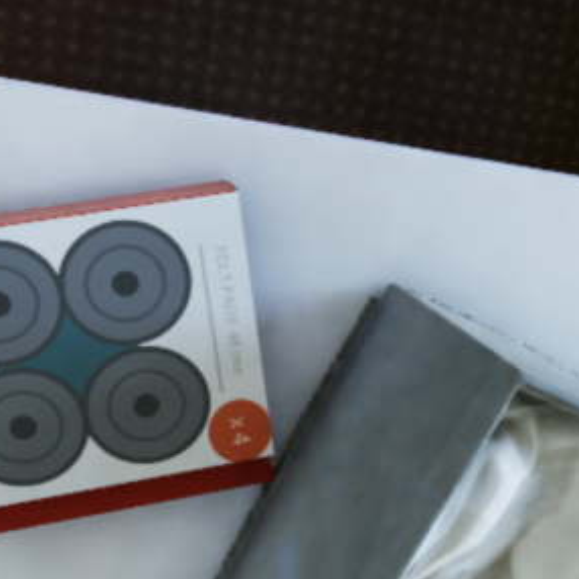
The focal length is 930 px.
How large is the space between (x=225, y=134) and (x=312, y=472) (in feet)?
0.468

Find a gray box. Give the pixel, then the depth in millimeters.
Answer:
(353, 454), 351 millimeters

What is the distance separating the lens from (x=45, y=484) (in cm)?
36.0

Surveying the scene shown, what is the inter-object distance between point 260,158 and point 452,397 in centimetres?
13.8

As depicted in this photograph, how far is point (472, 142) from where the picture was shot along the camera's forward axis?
1.235 metres

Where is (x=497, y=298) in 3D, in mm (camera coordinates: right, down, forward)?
(93, 4, 421)

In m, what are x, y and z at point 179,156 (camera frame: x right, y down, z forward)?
(-0.045, -0.054, 0.382)

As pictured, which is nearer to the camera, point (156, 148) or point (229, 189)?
point (229, 189)

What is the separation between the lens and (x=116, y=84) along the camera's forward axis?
1.136 meters

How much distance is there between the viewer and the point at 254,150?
387 mm

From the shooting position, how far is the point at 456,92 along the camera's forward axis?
1217mm

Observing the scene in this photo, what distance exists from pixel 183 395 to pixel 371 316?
0.307 ft

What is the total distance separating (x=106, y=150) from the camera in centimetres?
37.6

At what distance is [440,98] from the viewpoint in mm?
1215

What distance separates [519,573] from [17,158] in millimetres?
245

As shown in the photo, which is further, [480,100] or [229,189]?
[480,100]

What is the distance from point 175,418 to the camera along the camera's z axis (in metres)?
0.365

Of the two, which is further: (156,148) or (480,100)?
(480,100)
